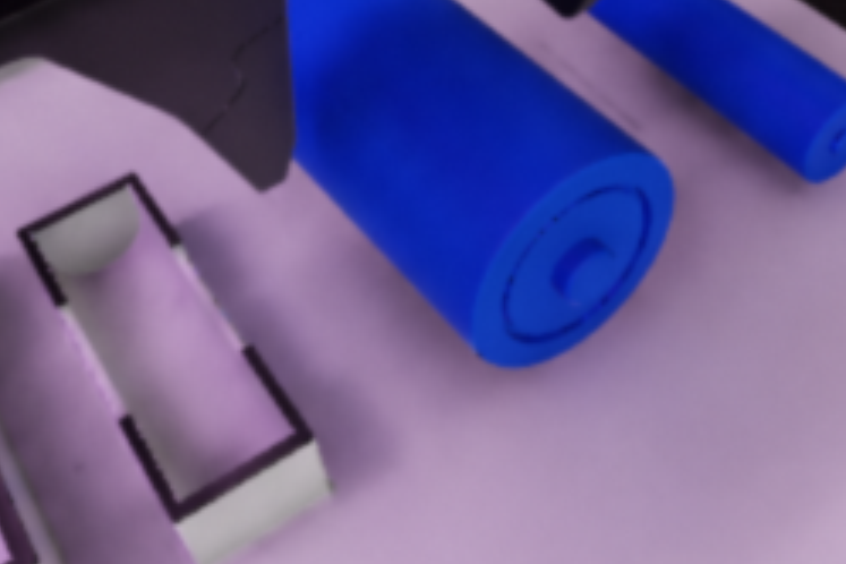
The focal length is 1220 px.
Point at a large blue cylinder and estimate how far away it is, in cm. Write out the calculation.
Position in the image: (416, 147)
Edges: (363, 230), (533, 61)
Span in pixels = √((533 - 363)² + (230 - 61)²) = 240 px
True span ≈ 3.1 cm
Distance from the camera = focal length × true span / span in pixels = 1220 × 3.1 / 240 = 15.8 cm
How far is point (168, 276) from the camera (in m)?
0.17
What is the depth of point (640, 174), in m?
0.15
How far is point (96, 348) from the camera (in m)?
0.17
